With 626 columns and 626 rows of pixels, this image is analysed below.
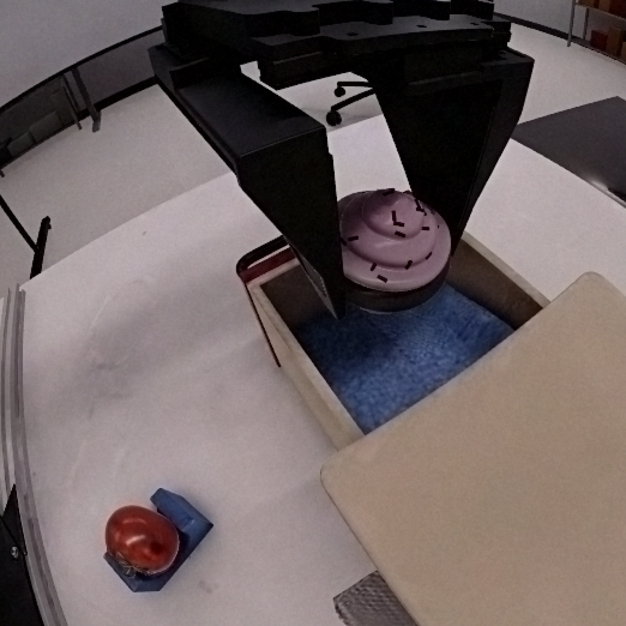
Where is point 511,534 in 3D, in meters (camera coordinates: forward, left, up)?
(0.089, -0.059, -0.067)

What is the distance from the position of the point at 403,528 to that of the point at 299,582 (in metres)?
0.119

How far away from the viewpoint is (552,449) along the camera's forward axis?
101mm

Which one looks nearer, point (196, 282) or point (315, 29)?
point (315, 29)

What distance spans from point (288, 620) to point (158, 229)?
37.3 cm

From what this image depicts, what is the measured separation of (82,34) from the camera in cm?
102.1

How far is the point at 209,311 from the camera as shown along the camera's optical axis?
0.299m

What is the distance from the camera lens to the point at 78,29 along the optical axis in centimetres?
99.8

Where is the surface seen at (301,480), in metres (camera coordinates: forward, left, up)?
(0.210, 0.007, -0.100)

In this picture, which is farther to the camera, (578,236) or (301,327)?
(578,236)

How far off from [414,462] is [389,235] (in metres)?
0.073

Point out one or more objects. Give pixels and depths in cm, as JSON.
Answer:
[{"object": "cupcake", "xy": [393, 278], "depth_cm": 12.2}, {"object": "wooden drawer box", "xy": [555, 570], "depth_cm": 7.8}, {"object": "red tomato", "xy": [140, 543], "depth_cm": 14.9}]

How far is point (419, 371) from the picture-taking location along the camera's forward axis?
19.6cm

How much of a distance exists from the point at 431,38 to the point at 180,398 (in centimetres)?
25.6

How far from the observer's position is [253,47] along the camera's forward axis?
2.58 inches

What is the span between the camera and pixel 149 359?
279 mm

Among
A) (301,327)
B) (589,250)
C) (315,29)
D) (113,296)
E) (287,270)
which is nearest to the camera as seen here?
(315,29)

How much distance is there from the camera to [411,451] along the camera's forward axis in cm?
11.2
